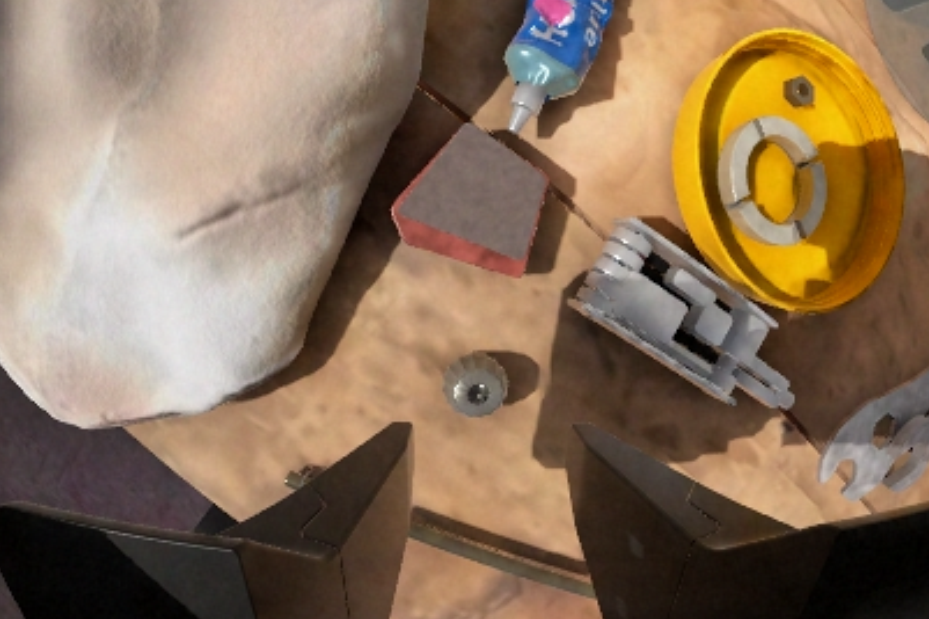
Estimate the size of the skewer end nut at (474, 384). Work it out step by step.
Actual size ≈ 1.8 cm
Edges: (442, 384), (506, 384)
Size in the image = 506 - 442 = 64 px
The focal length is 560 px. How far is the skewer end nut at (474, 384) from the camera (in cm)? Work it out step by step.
Depth = focal length * actual size / size in the image = 560 * 1.8 / 64 = 15.8 cm
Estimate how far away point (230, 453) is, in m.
0.16
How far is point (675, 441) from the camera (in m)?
0.17
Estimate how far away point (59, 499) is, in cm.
110.9
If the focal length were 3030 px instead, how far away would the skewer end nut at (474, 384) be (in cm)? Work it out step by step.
Depth = focal length * actual size / size in the image = 3030 * 1.8 / 64 = 85.2 cm
